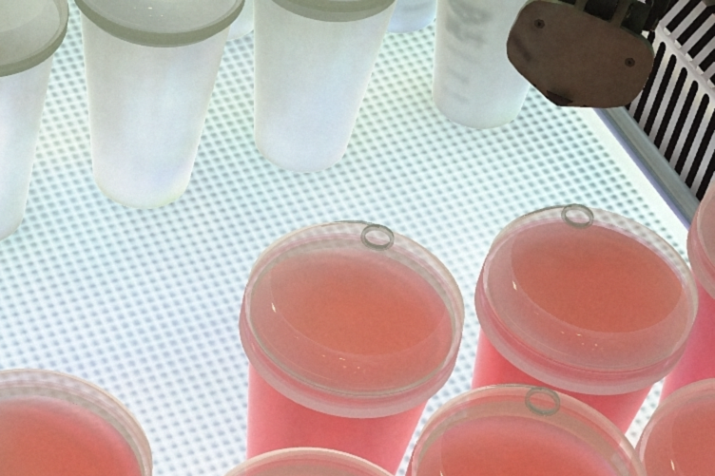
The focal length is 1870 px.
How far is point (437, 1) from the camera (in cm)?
107.6
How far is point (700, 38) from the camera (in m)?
1.060
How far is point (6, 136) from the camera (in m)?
0.957
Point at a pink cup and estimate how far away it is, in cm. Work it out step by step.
Location: (357, 295)
Endpoints: (239, 333), (457, 356)
Apparent size = √((457 - 239)² + (356 - 333)²) = 219 px
Actual size ≈ 8.8 cm
Distance = focal length × actual size / apparent size = 1870 × 8.8 / 219 = 75.1 cm
